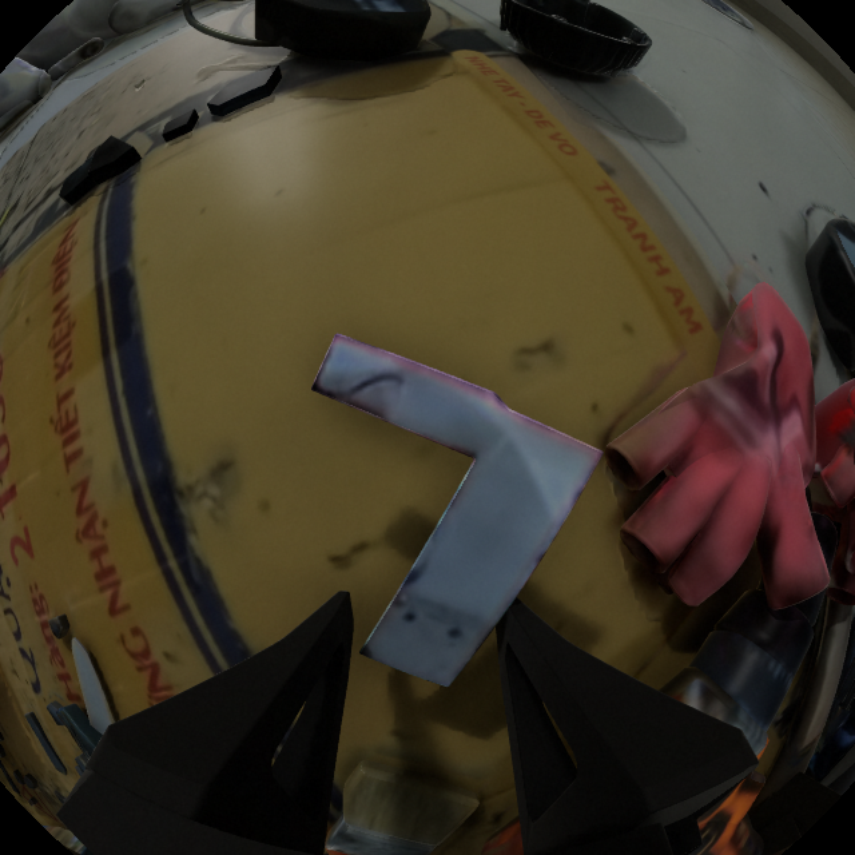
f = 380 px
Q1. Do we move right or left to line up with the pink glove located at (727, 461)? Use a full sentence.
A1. Compared with the jaws, the pink glove located at (727, 461) is off to the right.

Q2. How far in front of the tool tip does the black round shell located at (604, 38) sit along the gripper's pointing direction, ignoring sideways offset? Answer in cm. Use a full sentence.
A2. To be level with the black round shell located at (604, 38), the gripper must still advance 14 cm.

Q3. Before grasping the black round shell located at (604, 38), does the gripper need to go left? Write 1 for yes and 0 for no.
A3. 0

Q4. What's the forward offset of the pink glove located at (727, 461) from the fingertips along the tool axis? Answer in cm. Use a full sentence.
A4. To be level with the pink glove located at (727, 461), the gripper must still advance 2 cm.

